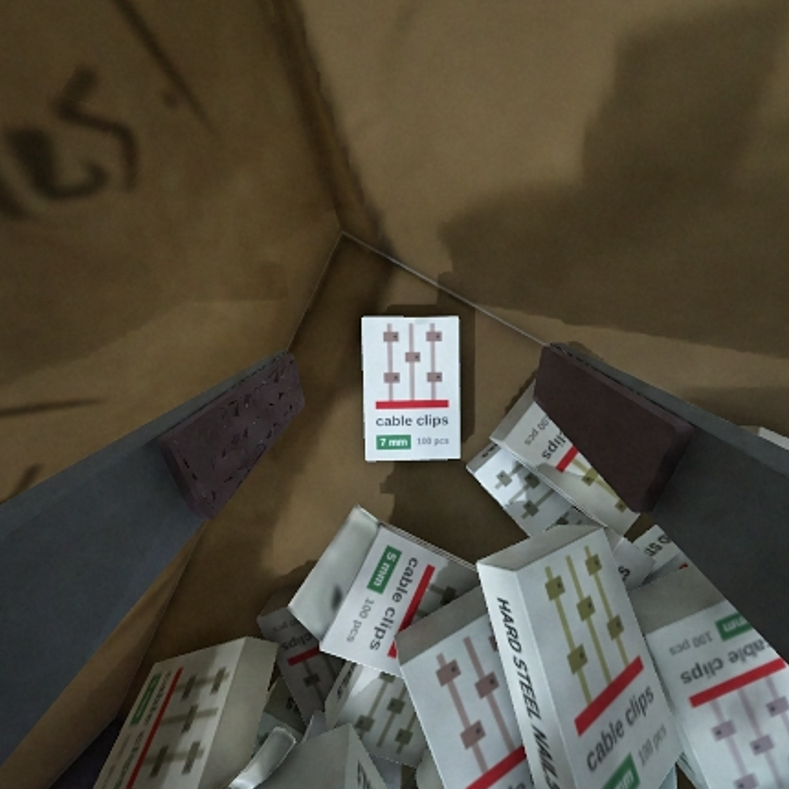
<question>Let me know the length of the small white cable clip box @ (406, 391).
A: 4.1 centimeters
B: 13.8 centimeters
C: 9.2 centimeters
D: 6.2 centimeters</question>
<answer>C</answer>
<question>What gripper opening do I need for the small white cable clip box @ (406, 391)?
A: 3.4 centimeters
B: 6.1 centimeters</question>
<answer>B</answer>
<question>What is the direct line distance between the small carton @ (558, 615) and the small white cable clip box @ (406, 391)?
A: 25.6 centimeters
B: 6.9 centimeters
C: 13.3 centimeters
D: 49.0 centimeters</question>
<answer>C</answer>
<question>Please tell me the depth of the small carton @ (558, 615) as seen from the camera.
A: 11.1 centimeters
B: 44.3 centimeters
C: 22.1 centimeters
D: 5.5 centimeters</question>
<answer>A</answer>
